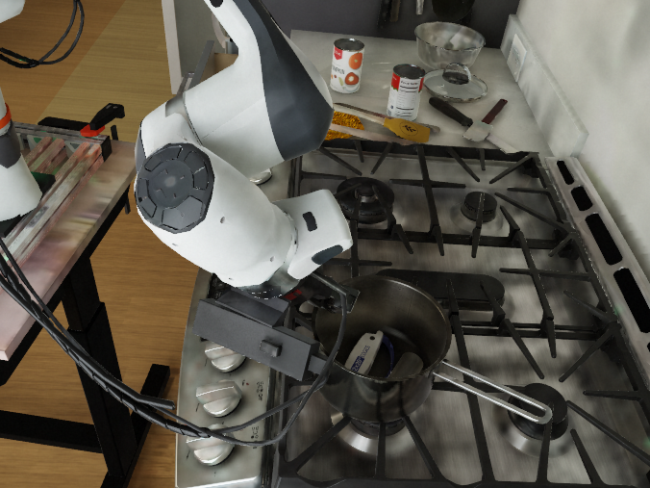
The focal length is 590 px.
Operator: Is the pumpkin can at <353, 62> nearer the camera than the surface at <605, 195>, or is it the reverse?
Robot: the surface at <605, 195>
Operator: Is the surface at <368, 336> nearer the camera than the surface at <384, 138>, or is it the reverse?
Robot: the surface at <368, 336>
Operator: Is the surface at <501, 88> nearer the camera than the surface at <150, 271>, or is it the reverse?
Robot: the surface at <501, 88>
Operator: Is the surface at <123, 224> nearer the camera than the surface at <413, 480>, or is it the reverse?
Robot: the surface at <413, 480>
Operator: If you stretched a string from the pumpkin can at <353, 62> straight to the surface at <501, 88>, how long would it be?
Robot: 1.4 ft
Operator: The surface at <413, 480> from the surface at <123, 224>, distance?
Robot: 6.7 ft
